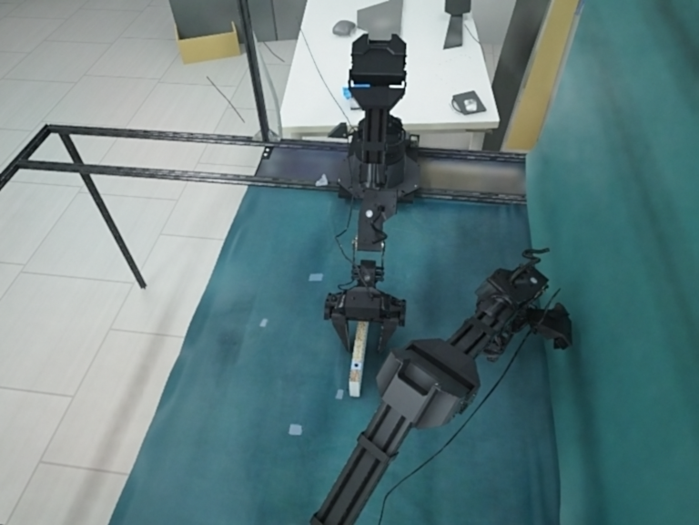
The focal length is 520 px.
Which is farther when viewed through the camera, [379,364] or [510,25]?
[510,25]

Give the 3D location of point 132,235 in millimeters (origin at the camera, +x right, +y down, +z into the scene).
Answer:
(-953, -118, 2272)

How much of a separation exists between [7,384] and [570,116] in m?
1.949

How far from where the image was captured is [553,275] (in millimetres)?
1056

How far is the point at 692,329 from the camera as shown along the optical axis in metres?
0.555

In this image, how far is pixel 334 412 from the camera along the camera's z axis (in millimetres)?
927

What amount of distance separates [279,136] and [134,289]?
998mm

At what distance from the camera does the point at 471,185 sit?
4.335 feet

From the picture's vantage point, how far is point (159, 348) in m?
1.886

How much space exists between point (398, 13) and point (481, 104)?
669 millimetres

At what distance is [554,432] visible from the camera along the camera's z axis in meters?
0.889

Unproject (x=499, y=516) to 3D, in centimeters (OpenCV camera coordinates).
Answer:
(23.3, 39.5, 80.6)

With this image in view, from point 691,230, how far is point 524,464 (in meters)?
0.472

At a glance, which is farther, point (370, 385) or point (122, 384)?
point (122, 384)

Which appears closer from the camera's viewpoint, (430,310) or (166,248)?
(430,310)

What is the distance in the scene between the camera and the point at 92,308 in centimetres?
201.5

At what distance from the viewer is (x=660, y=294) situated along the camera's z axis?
0.633m

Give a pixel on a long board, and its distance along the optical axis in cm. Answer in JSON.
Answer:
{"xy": [357, 378], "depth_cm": 91.1}
